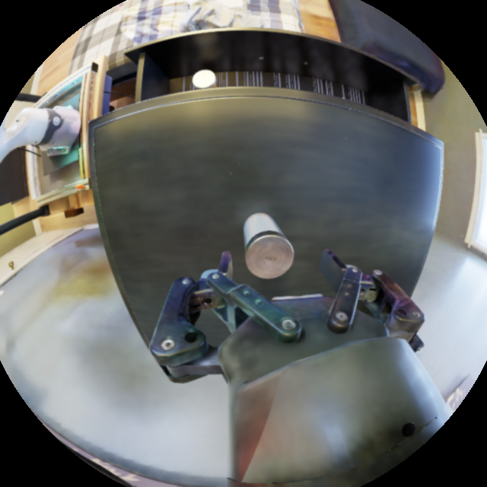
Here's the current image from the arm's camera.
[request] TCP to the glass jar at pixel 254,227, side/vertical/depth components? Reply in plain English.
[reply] 0.019 meters left, 0.017 meters up and 0.027 meters forward, relative to the hand.
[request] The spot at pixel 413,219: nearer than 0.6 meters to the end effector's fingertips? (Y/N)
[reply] Y.
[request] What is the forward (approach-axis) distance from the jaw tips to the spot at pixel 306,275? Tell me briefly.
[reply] Looks like 0.085 meters.
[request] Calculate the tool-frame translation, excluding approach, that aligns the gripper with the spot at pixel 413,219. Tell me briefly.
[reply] You'd move 0.296 meters right and 0.021 meters up.
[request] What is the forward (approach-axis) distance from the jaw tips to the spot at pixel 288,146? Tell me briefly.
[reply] Something like 0.086 meters.
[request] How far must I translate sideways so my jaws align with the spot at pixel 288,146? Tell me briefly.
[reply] Maybe 0.027 meters right.
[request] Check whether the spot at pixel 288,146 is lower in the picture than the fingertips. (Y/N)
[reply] N.
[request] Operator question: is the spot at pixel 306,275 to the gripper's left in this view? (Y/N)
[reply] N.
